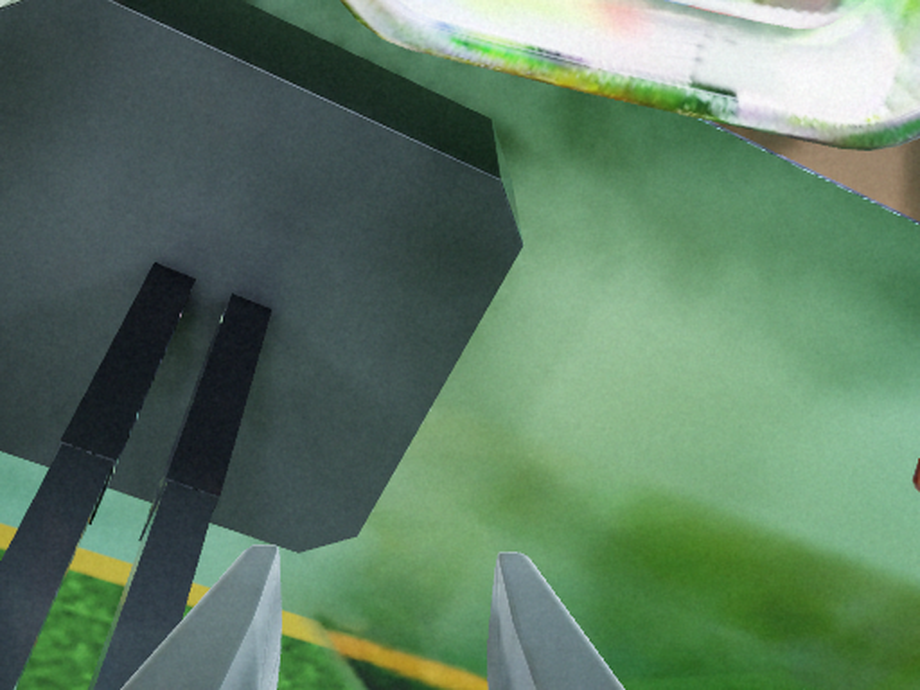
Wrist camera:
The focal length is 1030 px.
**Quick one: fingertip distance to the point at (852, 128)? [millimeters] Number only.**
124

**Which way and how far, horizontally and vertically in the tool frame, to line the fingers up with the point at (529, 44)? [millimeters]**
right by 22 / up by 33

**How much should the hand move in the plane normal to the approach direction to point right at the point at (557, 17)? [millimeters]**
right by 29 / up by 33

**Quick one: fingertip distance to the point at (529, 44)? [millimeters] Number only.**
104

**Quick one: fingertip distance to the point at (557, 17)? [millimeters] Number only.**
122

